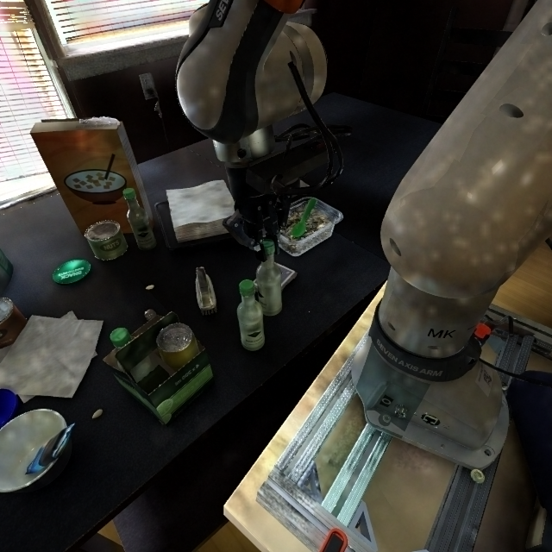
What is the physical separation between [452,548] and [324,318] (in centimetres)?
42.1

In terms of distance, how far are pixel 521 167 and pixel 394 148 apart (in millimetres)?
1212

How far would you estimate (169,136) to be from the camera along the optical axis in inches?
73.44

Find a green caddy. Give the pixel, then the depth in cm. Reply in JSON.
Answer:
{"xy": [165, 388], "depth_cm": 53.7}

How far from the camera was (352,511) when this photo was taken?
0.43 meters

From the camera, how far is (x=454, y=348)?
1.324 feet

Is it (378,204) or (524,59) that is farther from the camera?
(378,204)

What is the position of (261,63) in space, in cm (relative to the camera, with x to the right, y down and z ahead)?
(-1.3, -18.9, 31.2)

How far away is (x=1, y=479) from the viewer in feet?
1.66

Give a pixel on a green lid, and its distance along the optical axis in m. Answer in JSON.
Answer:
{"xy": [77, 271], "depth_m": 0.865}

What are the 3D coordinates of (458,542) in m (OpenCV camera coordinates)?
(0.216, 0.315, 0.417)

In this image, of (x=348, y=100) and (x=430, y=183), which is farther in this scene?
(x=348, y=100)

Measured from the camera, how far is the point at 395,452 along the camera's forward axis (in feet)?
1.70

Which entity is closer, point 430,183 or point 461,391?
point 430,183

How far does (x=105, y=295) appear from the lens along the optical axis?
2.671 feet

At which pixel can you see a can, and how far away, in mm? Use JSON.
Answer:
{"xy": [180, 344], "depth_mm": 540}

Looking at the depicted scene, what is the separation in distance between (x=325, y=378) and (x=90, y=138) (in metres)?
0.72

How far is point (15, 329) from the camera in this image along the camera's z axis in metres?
0.71

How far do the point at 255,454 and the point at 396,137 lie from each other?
1.23m

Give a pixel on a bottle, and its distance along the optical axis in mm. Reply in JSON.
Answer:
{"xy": [255, 341], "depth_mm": 678}

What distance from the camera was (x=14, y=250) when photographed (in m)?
0.94

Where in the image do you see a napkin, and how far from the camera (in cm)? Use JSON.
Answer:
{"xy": [67, 357], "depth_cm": 68.6}
